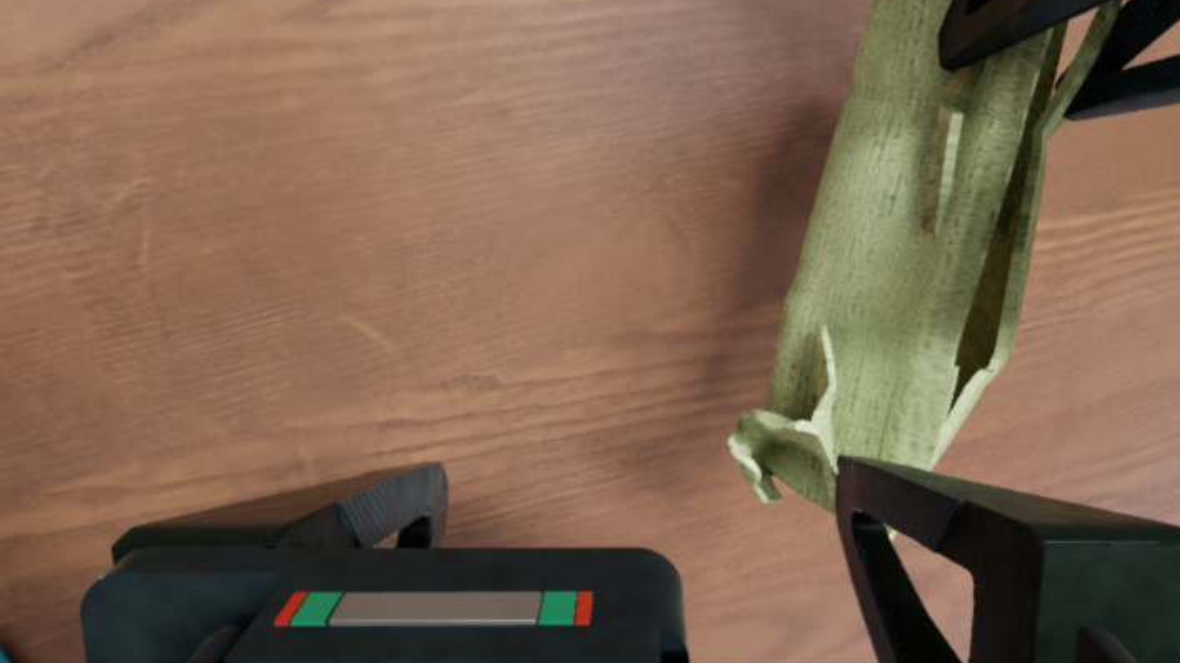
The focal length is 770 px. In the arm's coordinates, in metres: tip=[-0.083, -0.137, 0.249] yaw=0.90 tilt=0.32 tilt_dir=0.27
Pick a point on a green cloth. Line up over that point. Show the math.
Green cloth: pixel (914, 164)
Where the gripper would land: (528, 216)
Offset right in the image ≈ 0.097 m
Offset up in the image ≈ 0.058 m
Image right, in the arm's axes = (cos(yaw), sin(yaw)) = (cos(0.90), sin(0.90)) = (0.622, 0.783)
Image up, in the arm's axes = (-sin(yaw), cos(yaw)) = (-0.783, 0.622)
Move = offset right · image right + offset up · image up = 0.097 · (0.622, 0.783) + 0.058 · (-0.783, 0.622) = (0.015, 0.112) m
Target = tip + move = (-0.083, -0.137) + (0.015, 0.112) = (-0.068, -0.025) m
Distance to move = √(0.015² + 0.112²) = 0.113 m
Lined up before moving (within 0.02 m)? 0.113 ≥ 0.02, so no
